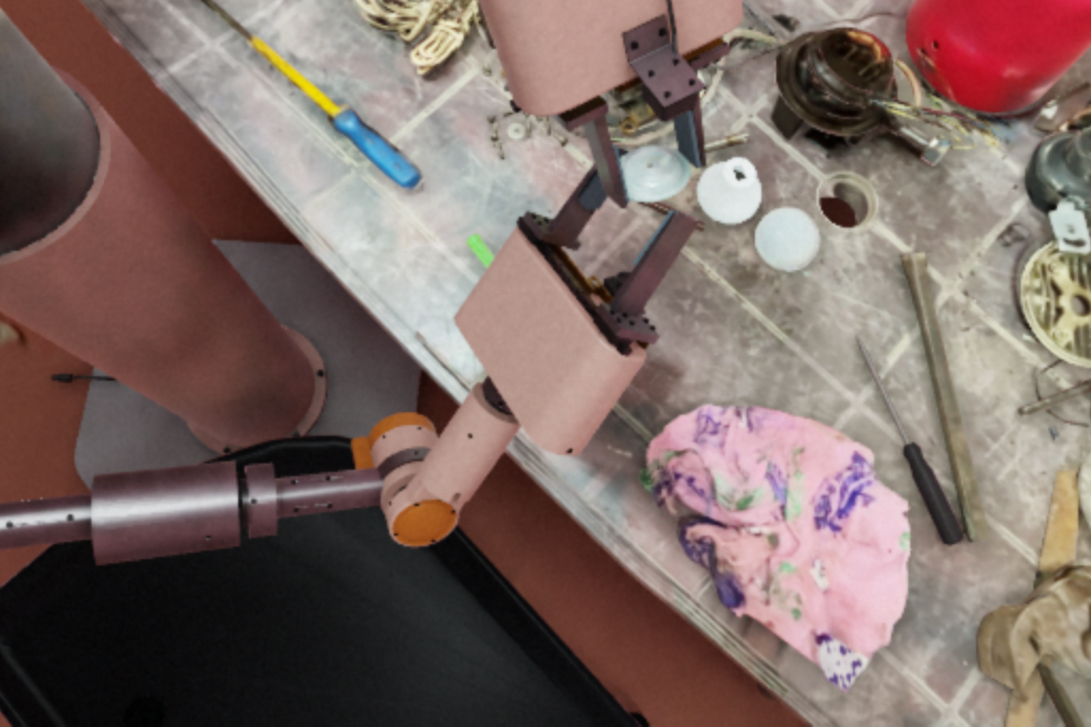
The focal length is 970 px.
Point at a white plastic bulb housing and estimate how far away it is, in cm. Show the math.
Position in the image: (722, 183)
Edges: (729, 159), (729, 223)
Size in pixels = 223 − 159 = 64 px
Physical size ≈ 5.8 cm
Distance = focal length × physical size / size in pixels = 970 × 5.8 / 64 = 87.9 cm
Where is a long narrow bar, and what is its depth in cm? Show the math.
Position in the image: (932, 328)
Edges: (912, 253), (980, 542)
Size in pixels = √((980 − 912)² + (542 − 253)²) = 297 px
Physical size ≈ 25.4 cm
Distance = focal length × physical size / size in pixels = 970 × 25.4 / 297 = 83.0 cm
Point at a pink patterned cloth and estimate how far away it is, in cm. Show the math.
Position in the image: (779, 481)
Edges: (661, 433), (903, 604)
Size in pixels = √((903 − 661)² + (604 − 433)²) = 296 px
Physical size ≈ 23.1 cm
Distance = focal length × physical size / size in pixels = 970 × 23.1 / 296 = 75.7 cm
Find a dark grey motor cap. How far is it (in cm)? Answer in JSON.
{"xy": [1060, 166], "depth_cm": 88.4}
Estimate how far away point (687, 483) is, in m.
0.770
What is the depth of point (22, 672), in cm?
98.5
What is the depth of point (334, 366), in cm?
149.5
